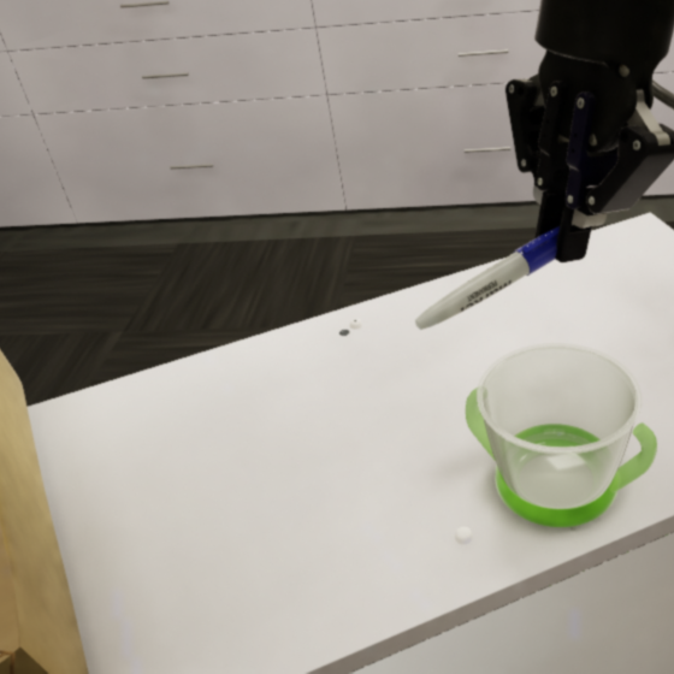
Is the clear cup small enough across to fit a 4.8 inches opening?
yes
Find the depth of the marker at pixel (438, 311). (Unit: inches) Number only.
18.3
